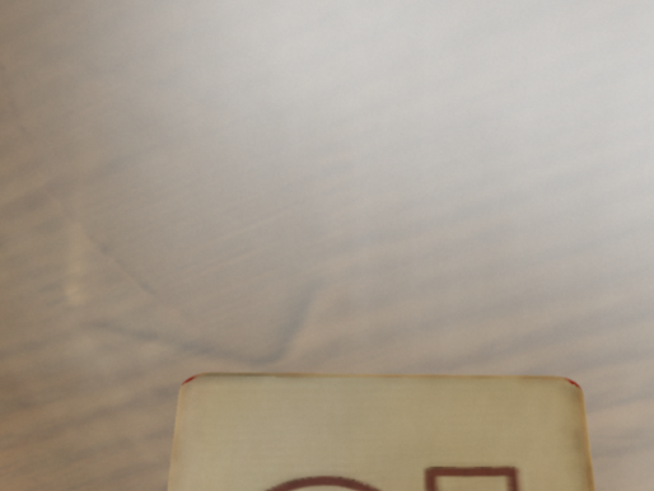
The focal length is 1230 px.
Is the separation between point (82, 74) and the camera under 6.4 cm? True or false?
false
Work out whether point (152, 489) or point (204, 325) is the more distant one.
point (152, 489)
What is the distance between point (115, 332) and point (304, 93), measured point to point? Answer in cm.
approximately 5.5 cm
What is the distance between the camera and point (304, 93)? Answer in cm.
approximately 15.5 cm
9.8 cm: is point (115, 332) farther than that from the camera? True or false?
true
